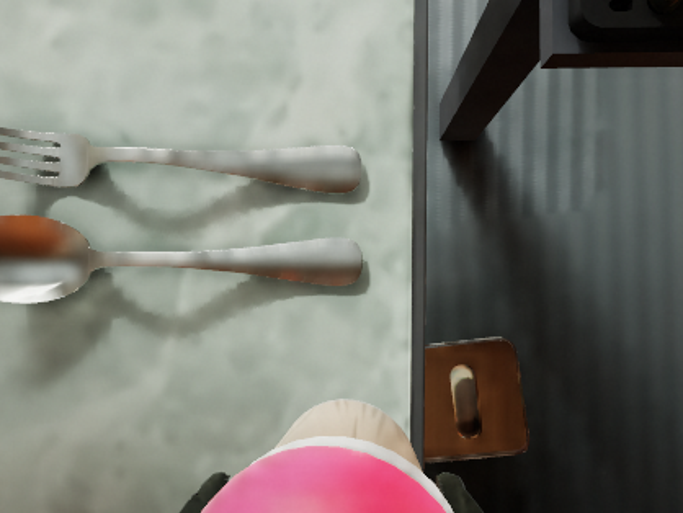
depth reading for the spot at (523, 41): 12.8 in
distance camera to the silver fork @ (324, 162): 7.6 in
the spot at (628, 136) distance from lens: 20.5 in
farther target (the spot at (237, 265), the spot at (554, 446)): the spot at (554, 446)
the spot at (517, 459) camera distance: 18.8 in
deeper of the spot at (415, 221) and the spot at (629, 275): the spot at (629, 275)
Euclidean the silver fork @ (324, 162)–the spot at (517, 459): 18.5 in
